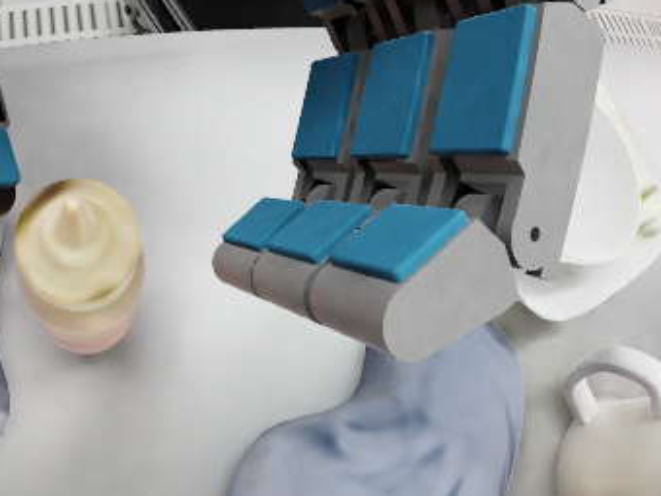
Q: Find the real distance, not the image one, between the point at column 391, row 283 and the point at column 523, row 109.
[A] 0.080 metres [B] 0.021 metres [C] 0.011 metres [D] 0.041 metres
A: D
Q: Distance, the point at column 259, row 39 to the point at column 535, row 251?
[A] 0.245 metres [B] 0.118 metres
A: A
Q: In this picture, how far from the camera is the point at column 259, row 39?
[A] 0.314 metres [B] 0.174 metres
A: A
